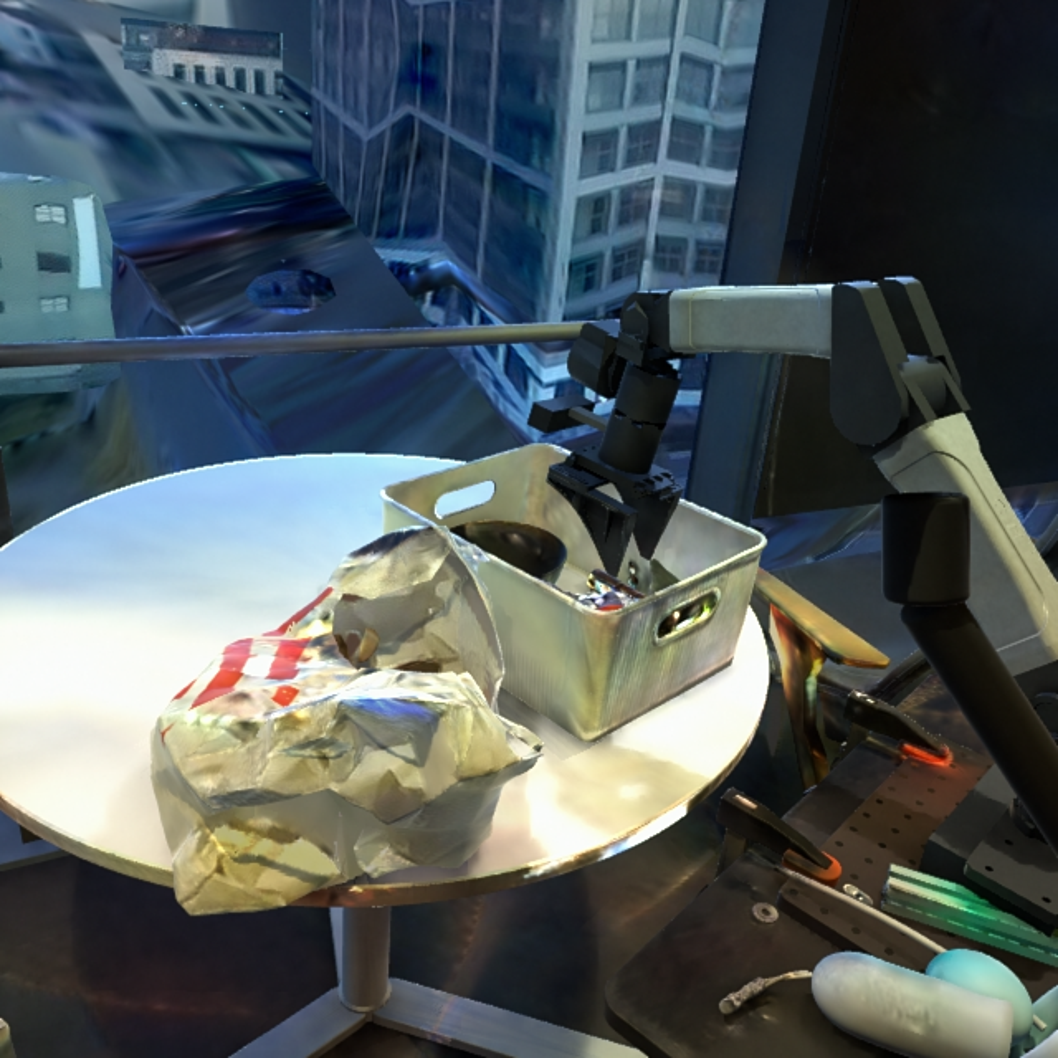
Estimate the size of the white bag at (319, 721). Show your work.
True size ≈ 32.4 cm
Endpoints: (150, 760), (500, 681)
Size in the image = √((500 - 150)² + (760 - 681)²) = 359 px
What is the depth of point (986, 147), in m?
2.192
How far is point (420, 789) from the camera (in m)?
0.742
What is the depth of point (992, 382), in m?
2.525
